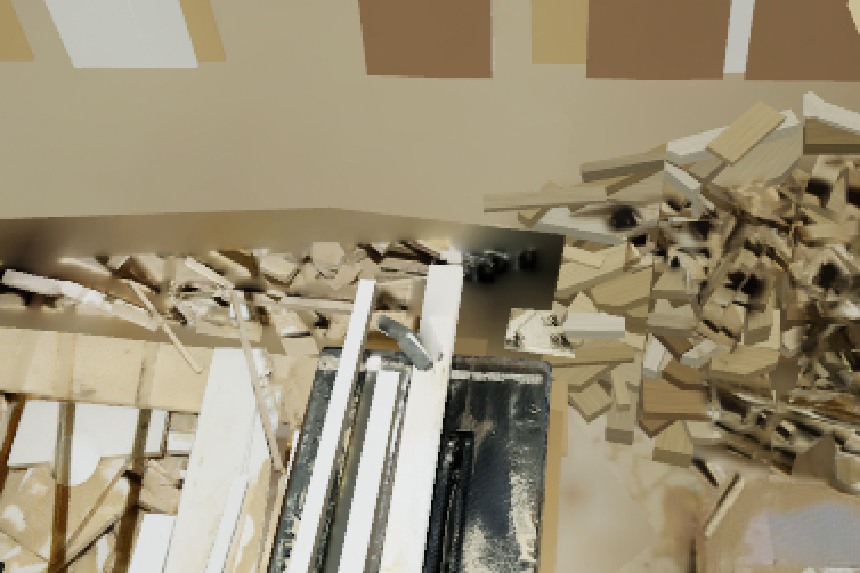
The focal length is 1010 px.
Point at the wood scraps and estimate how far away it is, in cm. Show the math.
Location: (765, 211)
Endpoints: (709, 202), (791, 208)
Size in the image = sqrt((791 - 709)**2 + (208 - 202)**2) = 82 px
Actual size ~ 16.6 cm
Depth = focal length * actual size / size in the image = 1010 * 16.6 / 82 = 204.5 cm
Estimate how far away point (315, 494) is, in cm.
128.8
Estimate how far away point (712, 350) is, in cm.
210.8
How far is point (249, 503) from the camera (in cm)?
155.9
